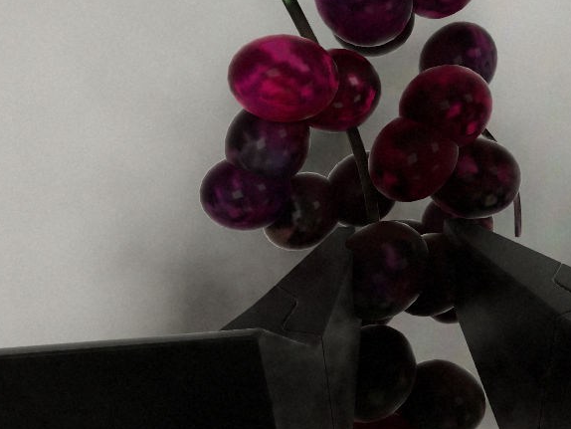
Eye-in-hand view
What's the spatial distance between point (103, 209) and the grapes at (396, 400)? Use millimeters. Close to 101 millimeters.
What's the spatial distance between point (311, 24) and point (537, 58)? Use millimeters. Close to 78 millimeters.
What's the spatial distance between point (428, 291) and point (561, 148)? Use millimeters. Close to 105 millimeters.
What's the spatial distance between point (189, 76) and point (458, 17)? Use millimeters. Close to 86 millimeters.
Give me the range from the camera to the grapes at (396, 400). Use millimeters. Around 94 millimeters.
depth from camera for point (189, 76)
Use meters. Around 0.151 meters.
